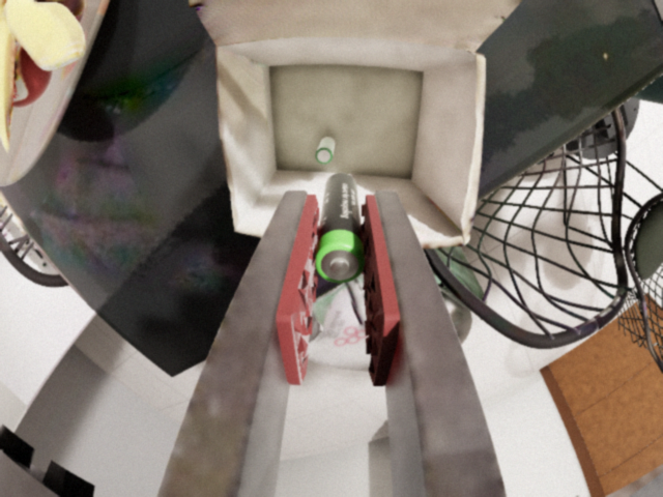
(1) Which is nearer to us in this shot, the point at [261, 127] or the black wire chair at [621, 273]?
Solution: The point at [261, 127].
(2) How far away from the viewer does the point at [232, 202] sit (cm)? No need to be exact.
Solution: 12 cm.
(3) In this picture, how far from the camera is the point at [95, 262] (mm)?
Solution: 281 mm.
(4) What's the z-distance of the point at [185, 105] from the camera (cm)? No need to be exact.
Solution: 20 cm.
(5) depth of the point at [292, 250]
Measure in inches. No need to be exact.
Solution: 2 in.
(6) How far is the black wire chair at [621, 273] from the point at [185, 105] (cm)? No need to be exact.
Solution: 57 cm.
